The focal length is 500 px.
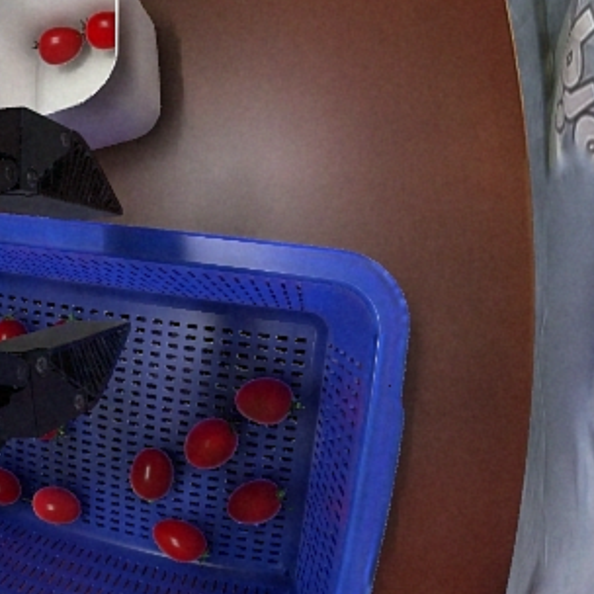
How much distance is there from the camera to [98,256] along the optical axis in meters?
0.221

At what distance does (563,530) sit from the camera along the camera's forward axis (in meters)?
0.303

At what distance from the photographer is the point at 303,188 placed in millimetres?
325

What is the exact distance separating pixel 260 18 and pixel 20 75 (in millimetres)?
185

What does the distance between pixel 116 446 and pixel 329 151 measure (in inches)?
9.97

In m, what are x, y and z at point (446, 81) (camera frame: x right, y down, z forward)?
(0.107, -0.151, 0.318)

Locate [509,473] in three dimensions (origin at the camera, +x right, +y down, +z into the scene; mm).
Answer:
(152, 129, 322)

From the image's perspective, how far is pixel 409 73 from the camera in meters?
0.319

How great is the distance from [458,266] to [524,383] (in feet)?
0.315

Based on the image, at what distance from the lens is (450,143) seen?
319 millimetres

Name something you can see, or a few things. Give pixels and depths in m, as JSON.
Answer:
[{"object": "red grape tomato", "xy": [243, 507], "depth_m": 0.294}]

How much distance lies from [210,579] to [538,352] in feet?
1.044

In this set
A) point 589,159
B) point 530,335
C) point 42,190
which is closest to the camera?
point 42,190

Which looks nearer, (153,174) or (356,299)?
(356,299)

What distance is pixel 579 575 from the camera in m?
0.263

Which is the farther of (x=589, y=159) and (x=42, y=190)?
(x=589, y=159)

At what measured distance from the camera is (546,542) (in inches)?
13.79

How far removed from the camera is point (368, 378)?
21.4cm
